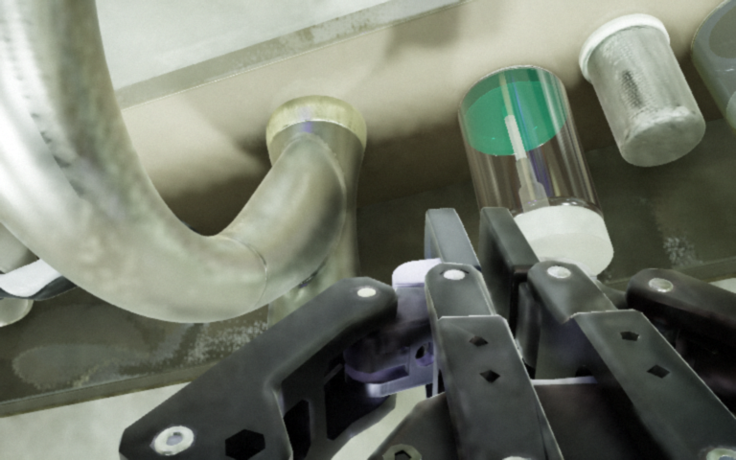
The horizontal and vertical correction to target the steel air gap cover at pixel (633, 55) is 11 cm right and 3 cm up.
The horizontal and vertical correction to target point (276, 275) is 6 cm left and 4 cm down.
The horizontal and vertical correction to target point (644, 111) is 11 cm right and 0 cm up.
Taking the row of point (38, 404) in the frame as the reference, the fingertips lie above it.
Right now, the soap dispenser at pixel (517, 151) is 16 cm from the gripper tips.
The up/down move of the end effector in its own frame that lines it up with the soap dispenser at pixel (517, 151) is 2 cm down.
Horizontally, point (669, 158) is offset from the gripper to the right.
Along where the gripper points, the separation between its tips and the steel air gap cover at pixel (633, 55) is 16 cm.
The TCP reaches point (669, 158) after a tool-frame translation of 13 cm right, 2 cm down and 15 cm forward.
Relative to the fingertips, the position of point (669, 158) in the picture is higher.
